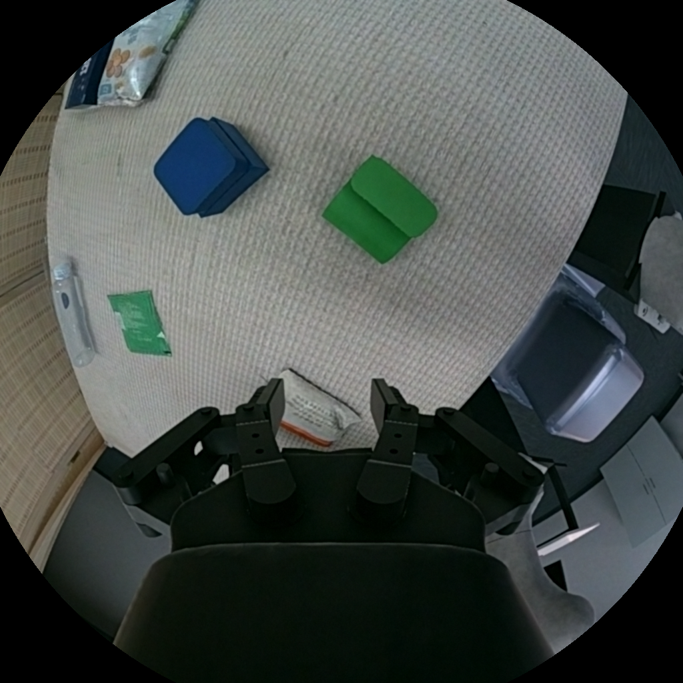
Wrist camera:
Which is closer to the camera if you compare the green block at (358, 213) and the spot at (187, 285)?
The green block at (358, 213)

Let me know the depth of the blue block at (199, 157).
13.4 cm

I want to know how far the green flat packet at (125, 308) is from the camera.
26.9 cm

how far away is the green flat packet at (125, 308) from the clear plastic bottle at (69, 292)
11.4 cm

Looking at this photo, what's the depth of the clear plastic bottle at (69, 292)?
22.8 cm

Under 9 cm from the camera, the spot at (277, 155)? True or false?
False

